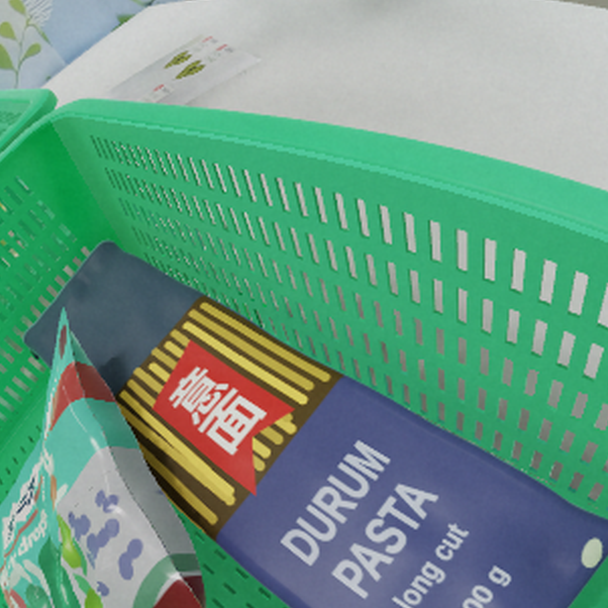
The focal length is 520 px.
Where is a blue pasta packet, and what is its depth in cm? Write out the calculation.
Position in the image: (301, 471)
Edge pixels: (248, 572), (355, 379)
Apparent size = √((355 − 248)² + (572 − 379)²) = 221 px
Actual size ≈ 6.7 cm
Distance = focal length × actual size / apparent size = 520 × 6.7 / 221 = 15.8 cm
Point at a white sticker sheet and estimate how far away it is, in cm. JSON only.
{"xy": [184, 63], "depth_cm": 47.7}
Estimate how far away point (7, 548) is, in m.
0.19
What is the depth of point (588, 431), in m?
0.13
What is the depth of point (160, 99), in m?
0.44
